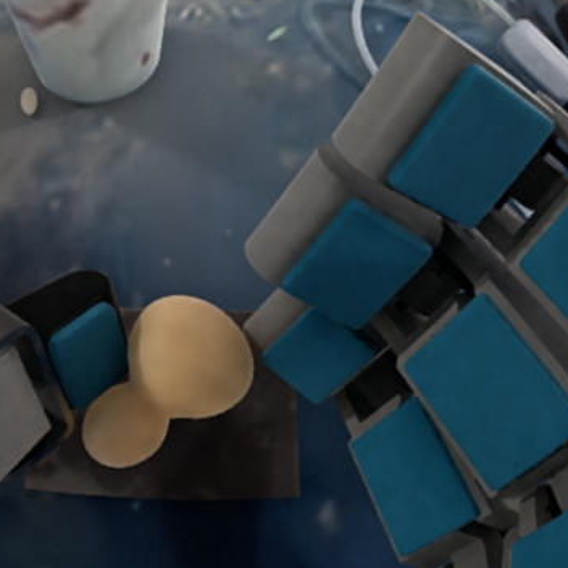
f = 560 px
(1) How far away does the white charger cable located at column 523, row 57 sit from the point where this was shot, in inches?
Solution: 9.1 in
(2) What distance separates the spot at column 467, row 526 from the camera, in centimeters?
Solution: 11.1 cm
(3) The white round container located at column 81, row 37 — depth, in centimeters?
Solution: 15.9 cm
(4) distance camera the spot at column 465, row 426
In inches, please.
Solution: 3.9 in
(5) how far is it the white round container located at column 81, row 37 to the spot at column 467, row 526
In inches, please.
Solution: 6.9 in
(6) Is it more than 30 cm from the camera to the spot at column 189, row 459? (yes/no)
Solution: no
